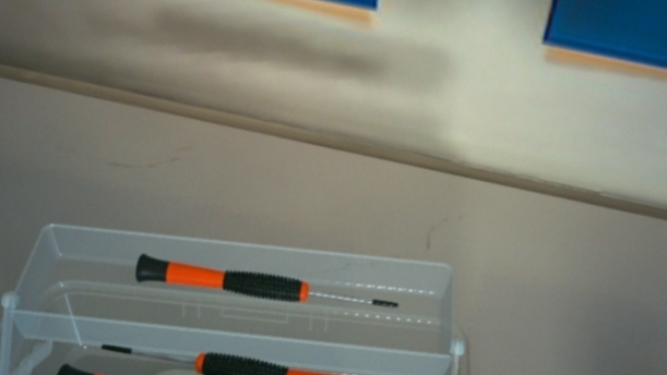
Depth comparison of the orange black screwdriver at x=170, y=274 and the surface at x=378, y=207: the farther is the surface at x=378, y=207.
The camera sees the surface at x=70, y=129 at a depth of 77.0 cm.
Judging by eye, the surface at x=647, y=40 is 64.5 cm from the camera.
The distance from the camera to the surface at x=378, y=98 is 74.5 cm.
In this image, the depth of the surface at x=349, y=81 is roughly 74.1 cm.
Measured from the camera, the surface at x=643, y=112 is 68.6 cm away.
Seen from the camera, the surface at x=490, y=59 lies at a depth of 69.0 cm.
